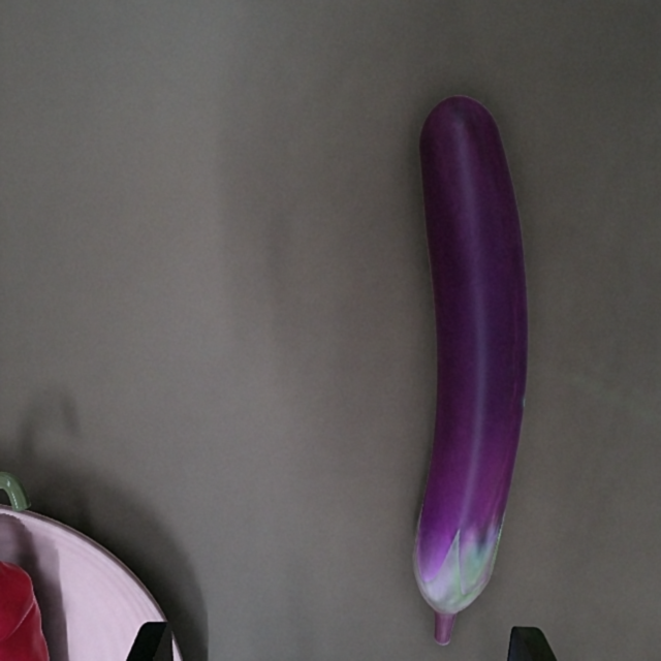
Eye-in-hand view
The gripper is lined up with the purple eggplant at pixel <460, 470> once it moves 54 mm to the right and 2 mm up.
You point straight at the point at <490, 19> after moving 68 mm to the right and 192 mm up.
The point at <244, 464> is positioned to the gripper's left.
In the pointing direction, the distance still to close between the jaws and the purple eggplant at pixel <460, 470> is 91 mm.
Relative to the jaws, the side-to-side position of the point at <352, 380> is 9 mm to the right.
